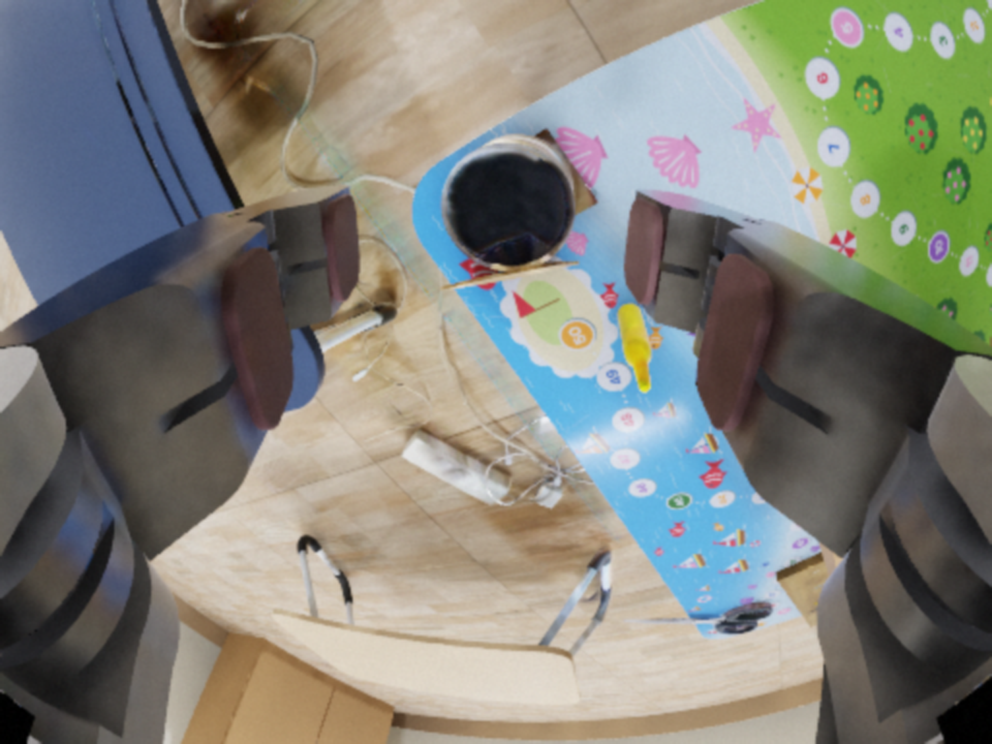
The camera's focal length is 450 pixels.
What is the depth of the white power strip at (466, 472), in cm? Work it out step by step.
Real span ≈ 18.8 cm
Edges: (408, 439), (505, 495)
Apparent span = √((505 − 408)² + (495 − 439)²) = 112 px
Depth = focal length × real span / apparent span = 450 × 18.8 / 112 = 75.5 cm
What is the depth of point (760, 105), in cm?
15.4
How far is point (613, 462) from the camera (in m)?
0.294
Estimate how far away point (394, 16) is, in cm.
36.9
